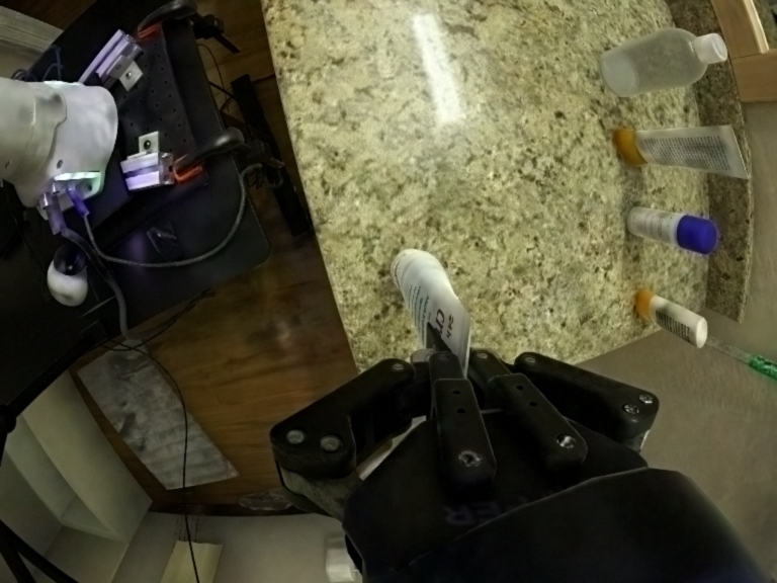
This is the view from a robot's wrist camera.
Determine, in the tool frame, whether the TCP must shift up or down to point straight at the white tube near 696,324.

down

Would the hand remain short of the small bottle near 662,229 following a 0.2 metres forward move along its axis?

no

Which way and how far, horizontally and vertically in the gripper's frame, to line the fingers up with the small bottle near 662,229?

right: 0.270 metres, up: 0.056 metres

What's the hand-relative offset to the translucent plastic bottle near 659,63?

right: 0.227 metres, up: 0.219 metres, forward: 0.076 metres

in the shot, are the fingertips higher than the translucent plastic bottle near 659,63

no

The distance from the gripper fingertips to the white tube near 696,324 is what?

0.316 metres

